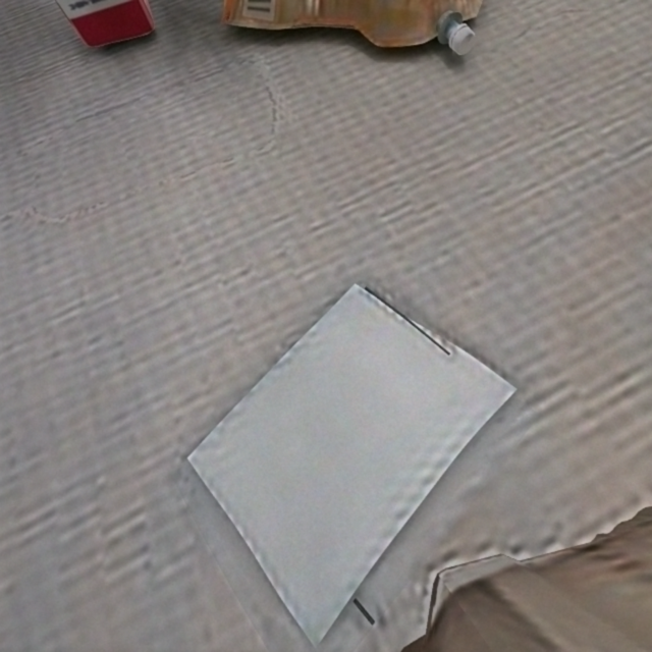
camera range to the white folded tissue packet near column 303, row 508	6 inches
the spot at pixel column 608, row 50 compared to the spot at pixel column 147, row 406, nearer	the spot at pixel column 147, row 406
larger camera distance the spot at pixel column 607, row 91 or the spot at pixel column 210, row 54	the spot at pixel column 210, row 54
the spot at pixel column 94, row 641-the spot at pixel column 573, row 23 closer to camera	the spot at pixel column 94, row 641
